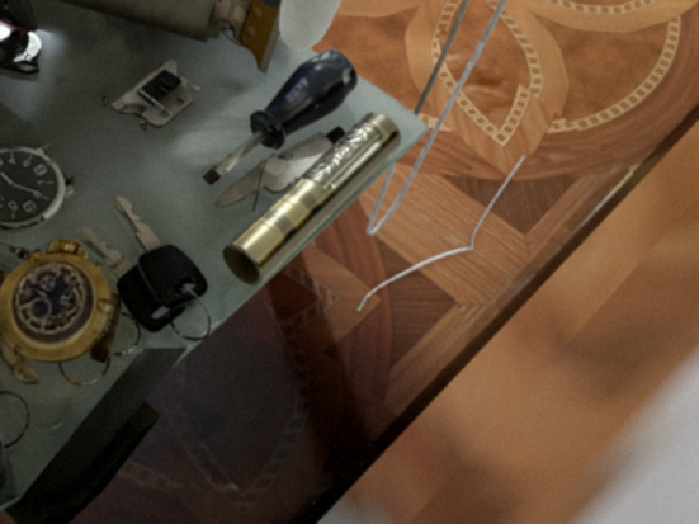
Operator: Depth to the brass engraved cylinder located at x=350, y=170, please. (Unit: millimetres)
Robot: 478 millimetres.
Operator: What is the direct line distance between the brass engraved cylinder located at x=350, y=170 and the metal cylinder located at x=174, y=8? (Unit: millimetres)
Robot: 125 millimetres.
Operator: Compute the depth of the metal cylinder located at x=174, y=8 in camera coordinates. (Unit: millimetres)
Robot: 509 millimetres.
